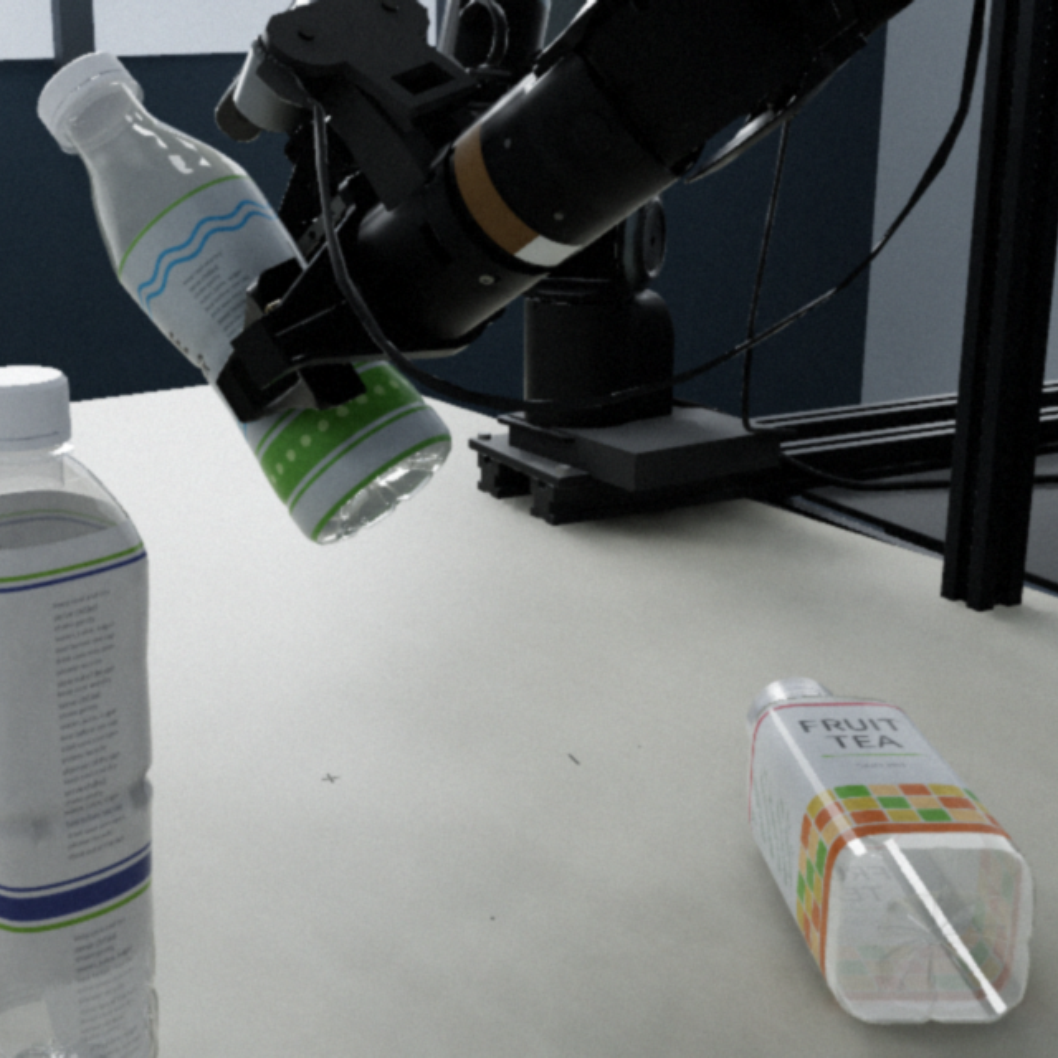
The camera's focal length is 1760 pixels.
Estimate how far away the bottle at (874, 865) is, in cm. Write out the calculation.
Real size ≈ 7.6 cm
Endpoints: (790, 908), (986, 810)
Apparent size = √((986 - 790)² + (908 - 810)²) = 219 px
Distance from the camera = focal length · real size / apparent size = 1760 · 7.6 / 219 = 61.1 cm
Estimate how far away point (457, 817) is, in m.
0.720
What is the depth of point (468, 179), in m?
0.583
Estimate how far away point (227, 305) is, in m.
0.693
